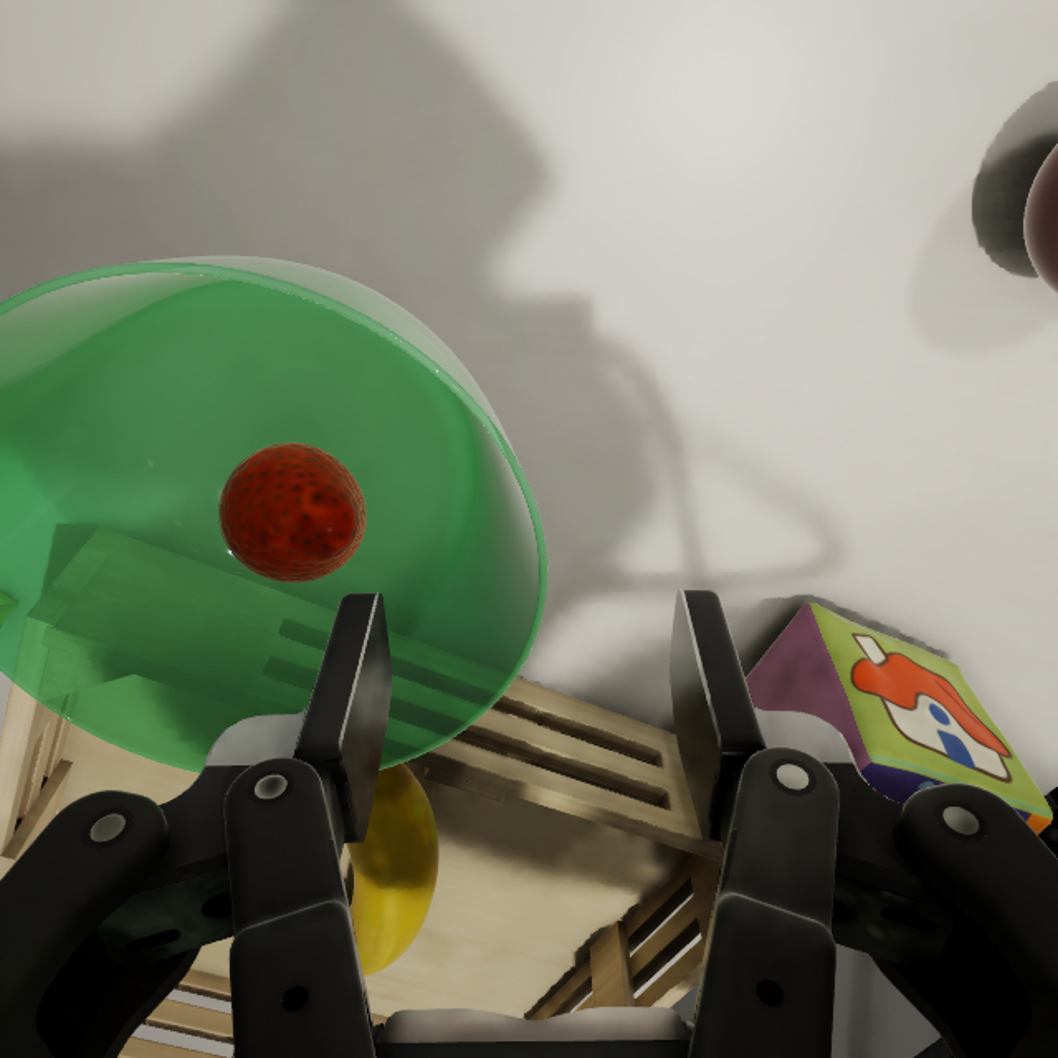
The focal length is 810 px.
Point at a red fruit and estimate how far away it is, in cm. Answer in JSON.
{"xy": [316, 523], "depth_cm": 22.7}
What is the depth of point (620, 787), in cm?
31.7
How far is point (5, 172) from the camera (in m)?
0.226
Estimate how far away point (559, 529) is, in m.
0.292
